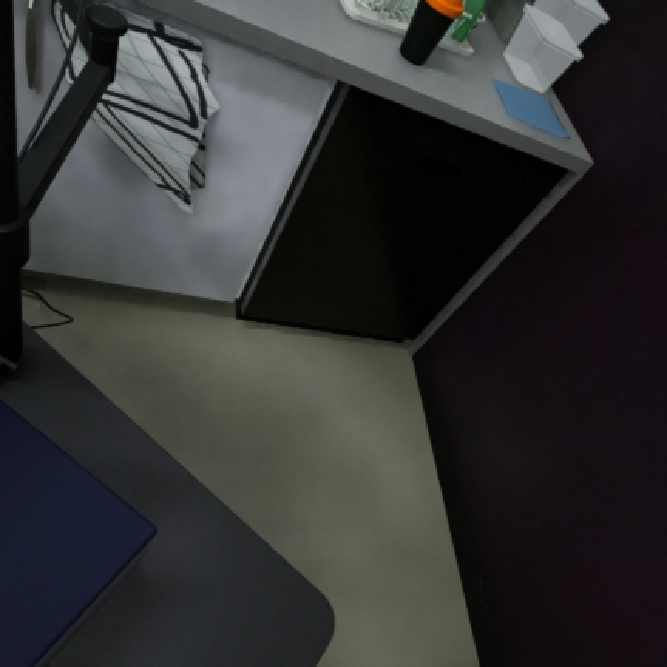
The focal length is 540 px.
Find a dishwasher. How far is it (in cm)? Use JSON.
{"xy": [443, 189], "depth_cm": 134.4}
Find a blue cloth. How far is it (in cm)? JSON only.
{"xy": [548, 121], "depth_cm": 134.3}
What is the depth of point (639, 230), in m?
1.201
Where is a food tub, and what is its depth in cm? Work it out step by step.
Pixel: (527, 50)
Endpoints: (514, 34), (559, 75)
Size in the image = sqrt((559 - 514)^2 + (75 - 34)^2) = 61 px
Real size: about 16.9 cm
Distance = focal length * real size / size in the image = 540 * 16.9 / 61 = 149.6 cm
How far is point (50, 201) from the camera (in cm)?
120.3
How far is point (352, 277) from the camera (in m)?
1.570
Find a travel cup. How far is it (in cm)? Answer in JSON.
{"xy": [428, 19], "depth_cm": 107.8}
